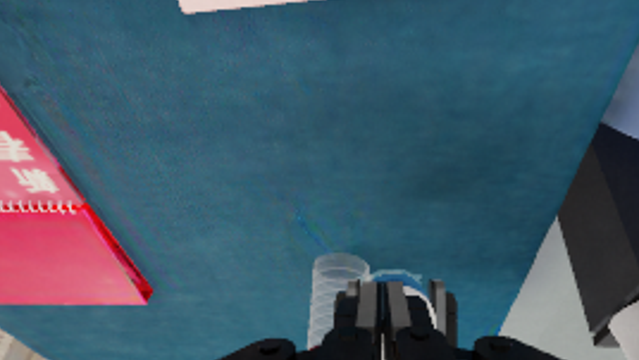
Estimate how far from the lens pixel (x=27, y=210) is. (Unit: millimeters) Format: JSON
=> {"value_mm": 468}
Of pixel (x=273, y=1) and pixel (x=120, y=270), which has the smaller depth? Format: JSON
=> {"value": "pixel (x=273, y=1)"}
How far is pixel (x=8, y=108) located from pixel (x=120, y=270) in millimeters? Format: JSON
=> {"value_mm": 205}
